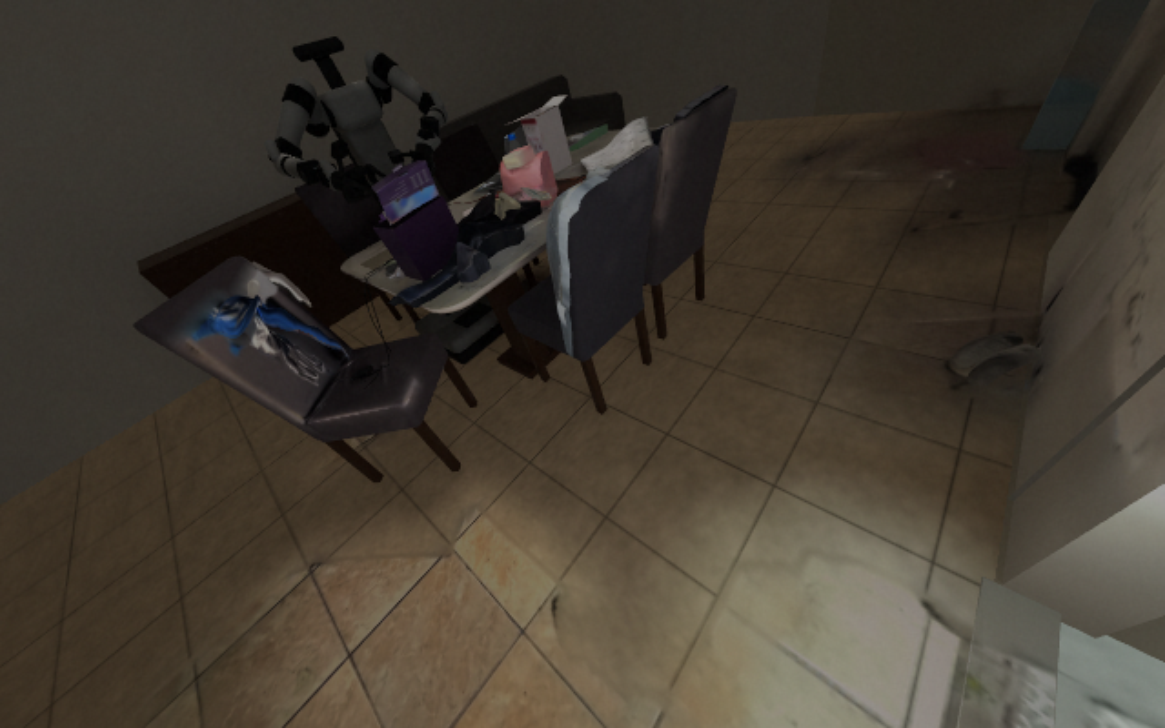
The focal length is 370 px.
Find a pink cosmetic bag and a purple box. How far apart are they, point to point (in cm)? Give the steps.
Pink cosmetic bag: at (545, 177), depth ≈ 144.1 cm
Purple box: at (428, 228), depth ≈ 121.4 cm
Offset across the image ≈ 45.1 cm
Depth offset = 144.1 − 121.4 = 22.7 cm
Total distance = √(offset across the image² + depth offset²) = √(45.1² + 22.7²) = 50.5 cm
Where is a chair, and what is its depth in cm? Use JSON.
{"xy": [354, 408], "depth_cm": 137.0}
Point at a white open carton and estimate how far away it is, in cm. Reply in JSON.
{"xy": [554, 141], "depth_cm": 170.7}
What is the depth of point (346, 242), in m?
2.399
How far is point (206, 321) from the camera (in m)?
1.211
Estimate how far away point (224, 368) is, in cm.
121.2
